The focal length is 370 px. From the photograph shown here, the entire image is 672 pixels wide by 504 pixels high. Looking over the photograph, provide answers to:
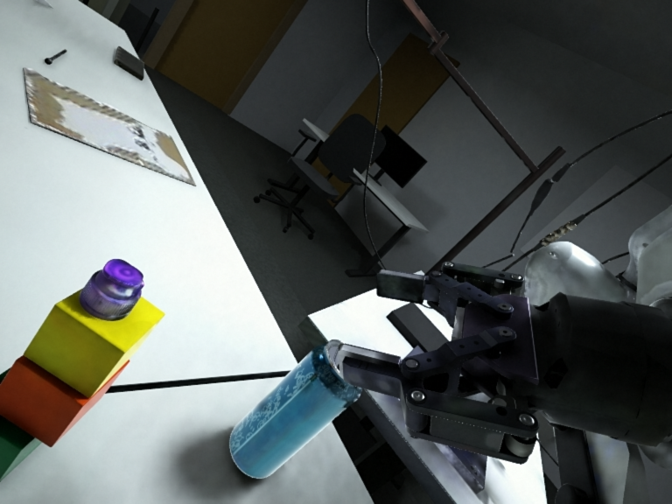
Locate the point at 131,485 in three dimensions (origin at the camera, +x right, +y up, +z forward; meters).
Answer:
(-0.174, -0.198, 0.310)

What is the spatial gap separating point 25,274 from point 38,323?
6.6cm

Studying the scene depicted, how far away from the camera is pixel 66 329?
0.22m

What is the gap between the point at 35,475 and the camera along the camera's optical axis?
0.895 feet

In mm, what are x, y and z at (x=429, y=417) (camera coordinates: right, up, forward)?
(49, -86, 190)

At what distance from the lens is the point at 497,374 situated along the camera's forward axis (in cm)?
20.7

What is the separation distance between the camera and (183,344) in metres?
0.46

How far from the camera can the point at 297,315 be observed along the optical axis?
220.1 centimetres

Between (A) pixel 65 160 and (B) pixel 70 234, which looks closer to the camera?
(B) pixel 70 234

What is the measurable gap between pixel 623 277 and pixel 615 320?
0.56 m

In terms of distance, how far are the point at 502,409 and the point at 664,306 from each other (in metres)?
0.12

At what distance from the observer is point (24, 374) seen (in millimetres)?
230

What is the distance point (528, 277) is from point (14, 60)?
3.360 feet

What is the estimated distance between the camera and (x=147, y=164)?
28.88 inches

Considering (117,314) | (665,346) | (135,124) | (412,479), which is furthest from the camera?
(412,479)

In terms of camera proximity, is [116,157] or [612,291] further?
[116,157]

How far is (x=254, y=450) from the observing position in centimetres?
37.0
